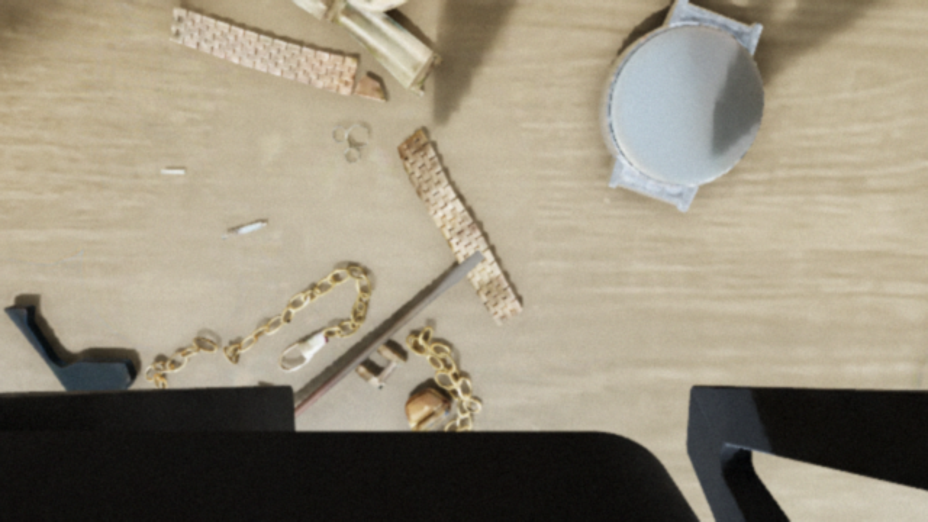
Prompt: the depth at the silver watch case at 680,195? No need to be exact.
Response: 18cm

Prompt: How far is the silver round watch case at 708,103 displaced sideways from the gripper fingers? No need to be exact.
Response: Right by 7cm

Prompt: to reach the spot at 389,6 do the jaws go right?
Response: No

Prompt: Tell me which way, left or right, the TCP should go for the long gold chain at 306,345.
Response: Left

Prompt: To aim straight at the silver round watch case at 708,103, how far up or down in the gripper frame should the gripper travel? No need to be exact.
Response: Up by 7cm

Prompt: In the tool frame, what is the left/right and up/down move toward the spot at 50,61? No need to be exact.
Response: Left by 13cm; up by 8cm

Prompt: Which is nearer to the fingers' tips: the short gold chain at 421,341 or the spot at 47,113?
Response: The short gold chain at 421,341

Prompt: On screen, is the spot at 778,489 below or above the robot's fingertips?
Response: Below

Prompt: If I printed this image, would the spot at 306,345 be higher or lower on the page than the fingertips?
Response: Higher

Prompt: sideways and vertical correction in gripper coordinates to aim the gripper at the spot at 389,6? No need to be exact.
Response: Left by 3cm; up by 9cm

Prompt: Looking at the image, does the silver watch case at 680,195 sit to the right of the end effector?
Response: Yes

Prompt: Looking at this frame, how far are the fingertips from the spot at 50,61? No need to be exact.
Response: 17cm

